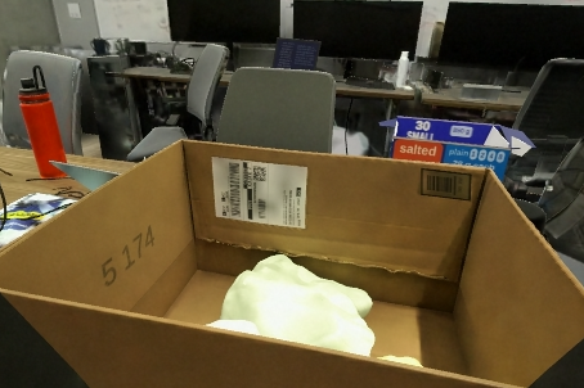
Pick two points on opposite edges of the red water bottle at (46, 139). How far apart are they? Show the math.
True size ≈ 27.8 cm
Endpoints: (28, 78), (57, 177)
Apparent size = √((57 - 28)² + (177 - 78)²) = 103 px
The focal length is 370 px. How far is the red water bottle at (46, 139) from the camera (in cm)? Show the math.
Depth = focal length · true size / apparent size = 370 · 27.8 / 103 = 99.9 cm
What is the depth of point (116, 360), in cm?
26.7
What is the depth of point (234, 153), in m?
0.56
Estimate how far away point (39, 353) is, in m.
0.05
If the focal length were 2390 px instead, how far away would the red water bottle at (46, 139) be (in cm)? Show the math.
Depth = focal length · true size / apparent size = 2390 · 27.8 / 103 = 645.1 cm
